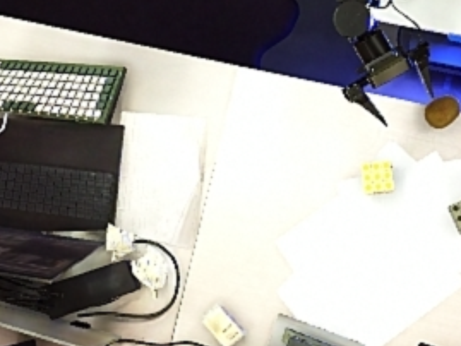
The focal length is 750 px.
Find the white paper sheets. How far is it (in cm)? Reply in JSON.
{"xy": [141, 213], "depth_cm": 153.1}
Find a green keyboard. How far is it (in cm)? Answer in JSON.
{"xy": [81, 89], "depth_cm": 156.2}
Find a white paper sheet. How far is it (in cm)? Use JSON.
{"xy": [287, 292], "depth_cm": 145.4}
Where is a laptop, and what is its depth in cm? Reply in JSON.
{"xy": [7, 185], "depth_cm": 157.0}
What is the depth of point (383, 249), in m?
1.431
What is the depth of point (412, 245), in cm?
142.3
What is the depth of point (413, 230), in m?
1.427
